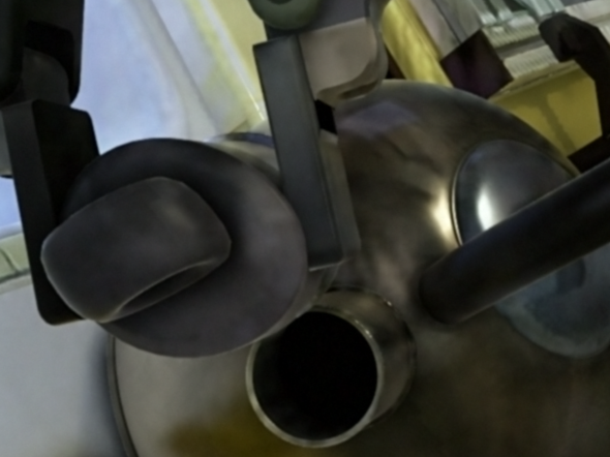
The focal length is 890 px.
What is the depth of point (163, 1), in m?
0.451
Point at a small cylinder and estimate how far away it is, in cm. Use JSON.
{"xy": [209, 223], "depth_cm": 12.7}
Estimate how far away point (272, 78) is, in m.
0.142
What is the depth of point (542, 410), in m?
0.264
